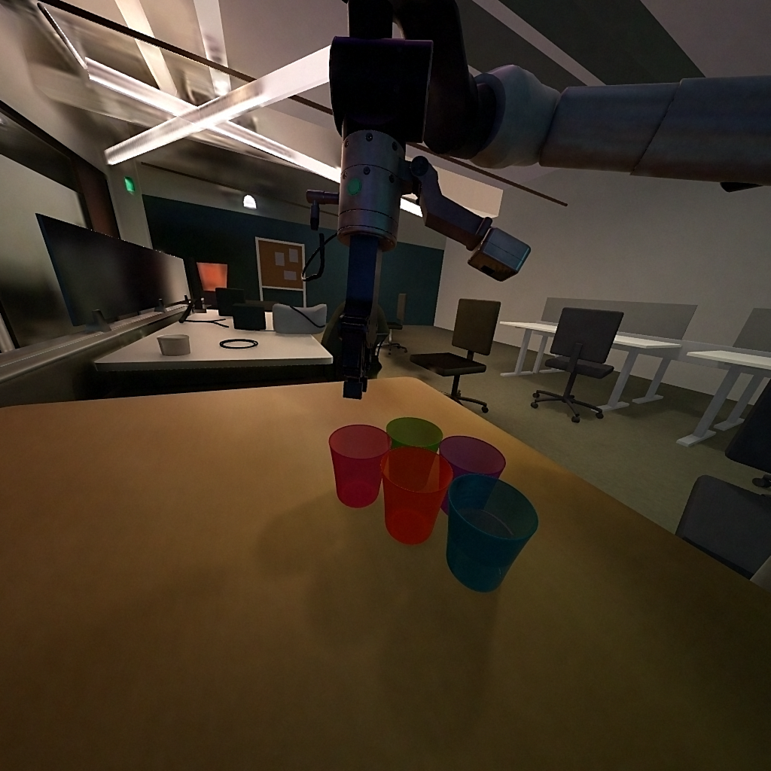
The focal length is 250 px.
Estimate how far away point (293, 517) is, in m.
0.287
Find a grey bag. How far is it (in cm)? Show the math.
Pixel: (300, 324)
Edge pixels: (272, 318), (325, 319)
Apparent size = √((325 − 272)² + (319 − 318)²) = 53 px
Real size ≈ 26.3 cm
Distance = focal length × real size / apparent size = 250 × 26.3 / 53 = 124.1 cm
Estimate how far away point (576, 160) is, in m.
0.368
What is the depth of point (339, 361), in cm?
114.7
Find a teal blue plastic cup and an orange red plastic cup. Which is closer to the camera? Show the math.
Teal blue plastic cup: at (489, 542), depth ≈ 19.5 cm
Orange red plastic cup: at (409, 476), depth ≈ 30.4 cm
Compare the depths: 19.5 < 30.4
Closer: teal blue plastic cup
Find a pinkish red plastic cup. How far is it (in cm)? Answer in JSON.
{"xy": [359, 461], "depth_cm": 26.8}
